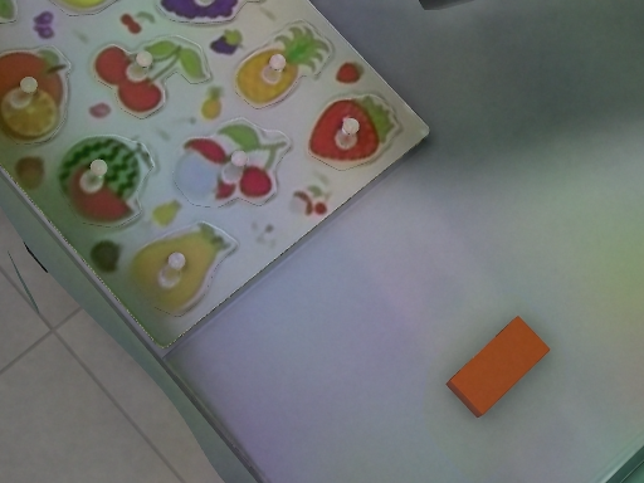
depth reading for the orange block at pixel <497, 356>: 73.6 centimeters
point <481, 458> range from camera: 73.3 centimeters
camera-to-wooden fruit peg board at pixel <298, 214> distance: 75.7 centimeters
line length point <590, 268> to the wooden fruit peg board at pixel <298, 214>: 18.7 centimeters
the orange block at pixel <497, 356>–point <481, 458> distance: 6.1 centimeters
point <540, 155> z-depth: 79.2 centimeters
